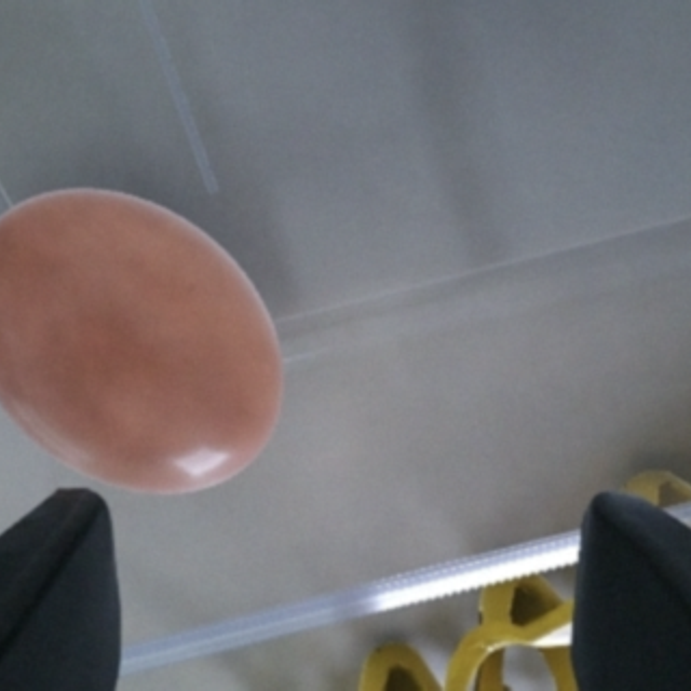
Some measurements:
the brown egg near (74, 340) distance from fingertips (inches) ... 2
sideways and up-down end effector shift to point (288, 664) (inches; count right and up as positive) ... [-1, -5]
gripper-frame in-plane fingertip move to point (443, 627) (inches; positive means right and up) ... [1, -5]
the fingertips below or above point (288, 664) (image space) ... above
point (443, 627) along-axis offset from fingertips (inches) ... 6
